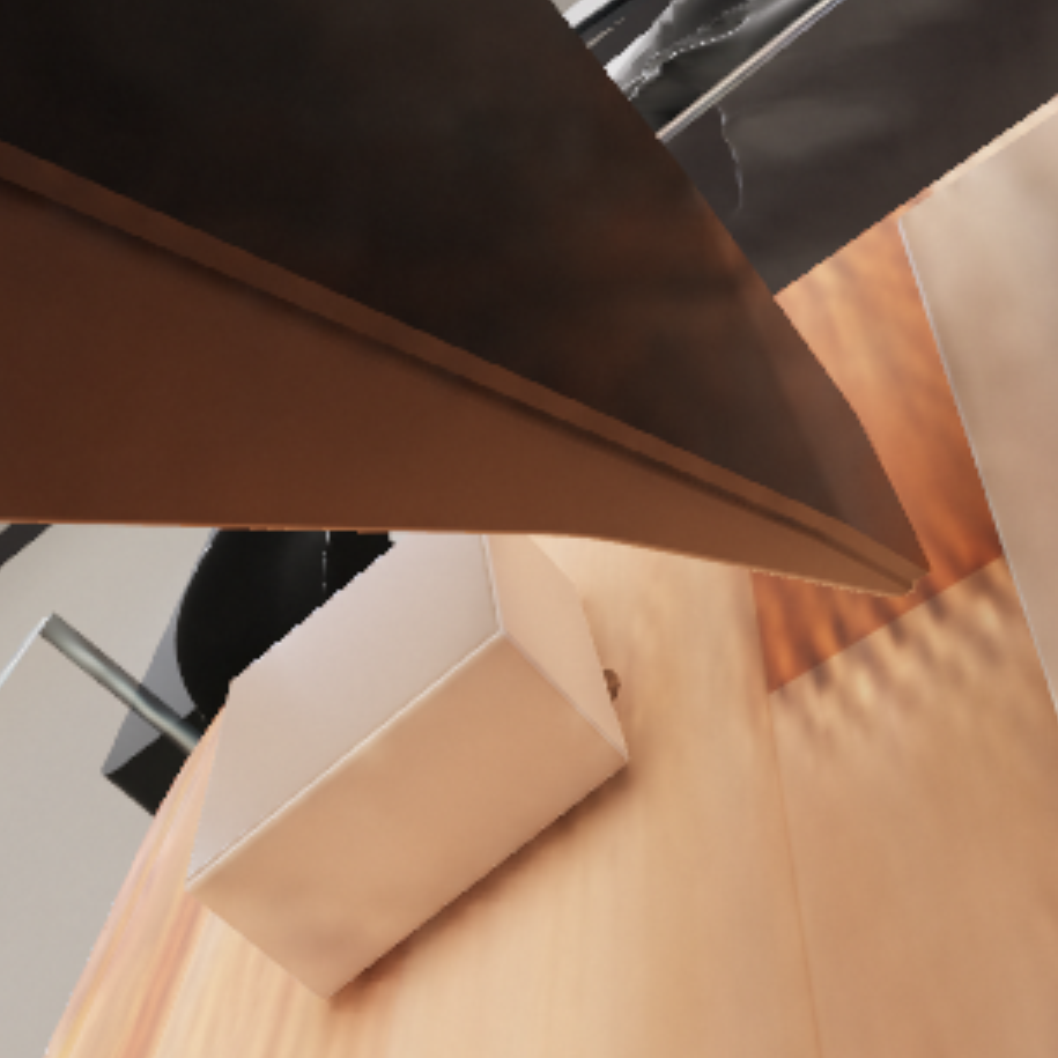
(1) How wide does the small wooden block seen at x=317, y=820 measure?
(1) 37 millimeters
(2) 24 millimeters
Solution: 1
